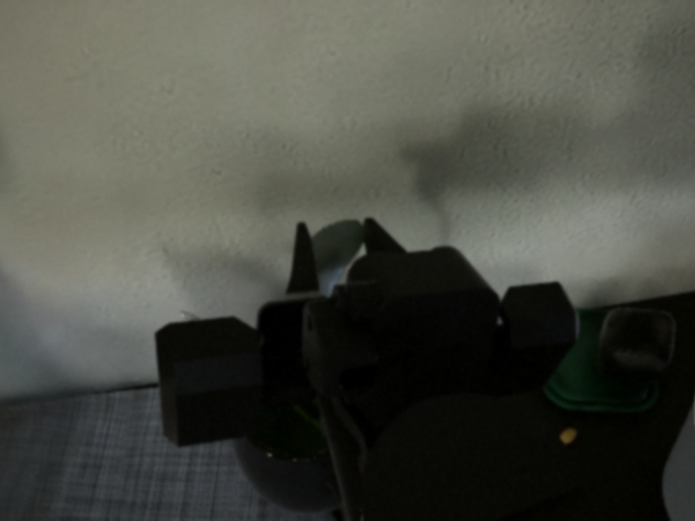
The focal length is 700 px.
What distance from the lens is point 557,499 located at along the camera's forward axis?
174 mm

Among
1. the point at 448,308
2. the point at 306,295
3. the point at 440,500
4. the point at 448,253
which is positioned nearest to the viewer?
the point at 440,500

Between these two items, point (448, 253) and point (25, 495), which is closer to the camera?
point (448, 253)

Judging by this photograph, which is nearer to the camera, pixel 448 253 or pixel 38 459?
pixel 448 253

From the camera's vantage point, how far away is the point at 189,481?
0.506 meters

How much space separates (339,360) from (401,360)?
2.9 cm

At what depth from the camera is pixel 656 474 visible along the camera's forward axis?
0.497 m

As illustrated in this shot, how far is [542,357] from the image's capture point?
1.040 ft

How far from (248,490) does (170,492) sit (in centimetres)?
5.6

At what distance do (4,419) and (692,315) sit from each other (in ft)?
1.830

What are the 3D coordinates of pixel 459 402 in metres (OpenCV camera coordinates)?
(0.031, 0.039, 0.189)

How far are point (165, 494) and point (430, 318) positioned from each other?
0.341 metres

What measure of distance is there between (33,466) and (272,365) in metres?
0.316

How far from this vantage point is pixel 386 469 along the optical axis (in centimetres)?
17.9

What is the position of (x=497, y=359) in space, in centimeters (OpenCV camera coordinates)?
(6.8, 4.5, 31.6)

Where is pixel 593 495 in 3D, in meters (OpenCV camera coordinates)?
(0.173, 0.166, 0.490)

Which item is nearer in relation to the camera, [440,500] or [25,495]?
[440,500]

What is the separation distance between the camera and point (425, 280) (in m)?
0.240

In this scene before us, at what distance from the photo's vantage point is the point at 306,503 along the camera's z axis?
16.98 inches

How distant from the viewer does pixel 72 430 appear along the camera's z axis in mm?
534

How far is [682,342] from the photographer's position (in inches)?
22.09

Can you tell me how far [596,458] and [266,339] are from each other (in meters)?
0.322

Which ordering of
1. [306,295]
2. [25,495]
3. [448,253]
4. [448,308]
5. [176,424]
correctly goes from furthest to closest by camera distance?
1. [25,495]
2. [306,295]
3. [176,424]
4. [448,253]
5. [448,308]
